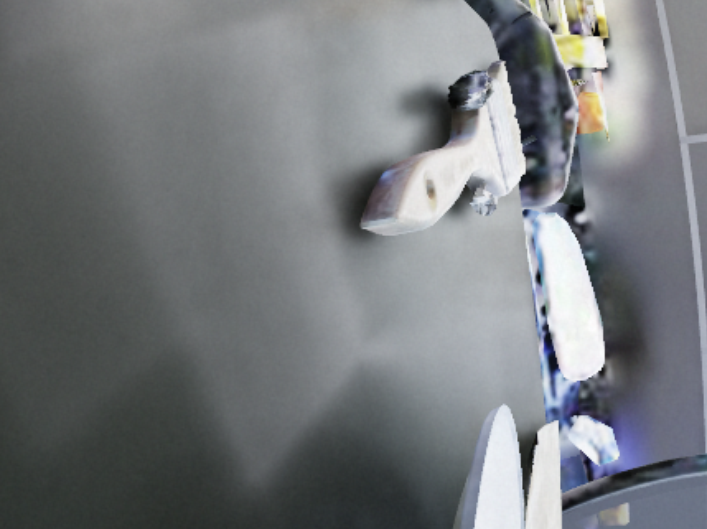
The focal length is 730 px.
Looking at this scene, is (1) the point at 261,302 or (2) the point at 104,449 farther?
(1) the point at 261,302

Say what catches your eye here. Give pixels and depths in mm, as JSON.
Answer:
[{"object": "paint brush", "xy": [482, 129], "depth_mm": 294}]

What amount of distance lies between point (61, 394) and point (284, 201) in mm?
84

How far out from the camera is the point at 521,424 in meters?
0.358

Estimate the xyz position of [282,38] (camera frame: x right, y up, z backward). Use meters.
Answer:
(-0.019, 0.060, -0.189)

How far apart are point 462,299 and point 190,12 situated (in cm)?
17.6

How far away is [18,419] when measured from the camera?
0.104m

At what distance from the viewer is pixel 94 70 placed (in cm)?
12.7

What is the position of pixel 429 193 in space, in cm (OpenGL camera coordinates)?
(2.4, 2.3, -23.4)

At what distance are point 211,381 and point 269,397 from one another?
0.070 ft

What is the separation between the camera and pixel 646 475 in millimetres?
839

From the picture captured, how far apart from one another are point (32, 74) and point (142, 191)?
0.032 m

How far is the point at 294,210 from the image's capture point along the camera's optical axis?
0.608 ft

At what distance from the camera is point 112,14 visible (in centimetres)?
13.2

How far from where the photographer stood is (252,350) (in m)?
0.163

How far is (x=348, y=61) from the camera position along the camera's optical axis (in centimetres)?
22.3

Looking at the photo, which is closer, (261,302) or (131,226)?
(131,226)
